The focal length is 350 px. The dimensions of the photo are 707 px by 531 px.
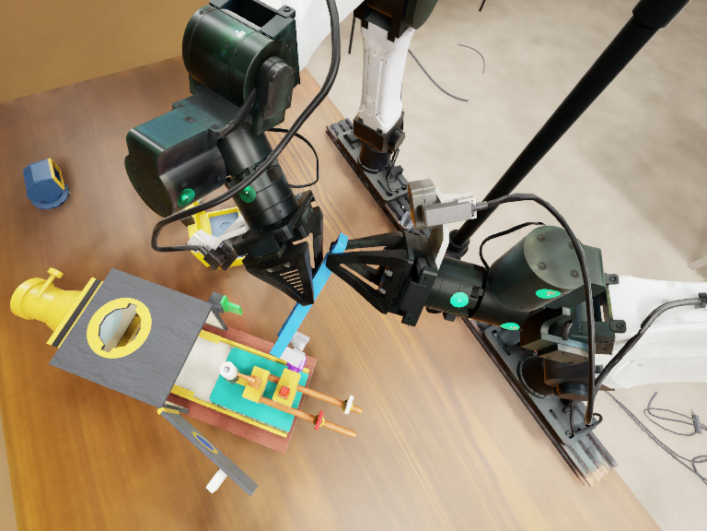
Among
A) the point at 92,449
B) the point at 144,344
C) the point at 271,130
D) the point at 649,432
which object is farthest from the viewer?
the point at 649,432

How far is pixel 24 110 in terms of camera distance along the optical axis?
0.734 metres

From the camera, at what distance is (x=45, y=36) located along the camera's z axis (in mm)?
687

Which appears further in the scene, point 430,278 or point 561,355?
point 561,355

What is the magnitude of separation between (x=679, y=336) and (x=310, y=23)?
410 mm

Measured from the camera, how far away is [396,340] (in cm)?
64.2

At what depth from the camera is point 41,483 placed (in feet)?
1.518

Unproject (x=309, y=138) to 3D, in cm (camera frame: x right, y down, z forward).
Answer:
(-10.8, -29.5, 81.7)

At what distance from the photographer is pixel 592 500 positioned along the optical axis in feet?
1.918

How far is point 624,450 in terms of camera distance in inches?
55.14

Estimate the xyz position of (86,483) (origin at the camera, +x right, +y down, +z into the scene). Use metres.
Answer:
(-0.390, 0.318, 0.473)

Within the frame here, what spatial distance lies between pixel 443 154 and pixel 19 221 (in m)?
1.768

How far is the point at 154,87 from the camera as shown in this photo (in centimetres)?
82.0

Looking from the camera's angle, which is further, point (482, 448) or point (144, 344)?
point (482, 448)

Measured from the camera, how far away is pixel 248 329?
607mm

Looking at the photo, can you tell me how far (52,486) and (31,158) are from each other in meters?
0.647

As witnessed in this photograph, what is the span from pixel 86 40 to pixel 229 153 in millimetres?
772
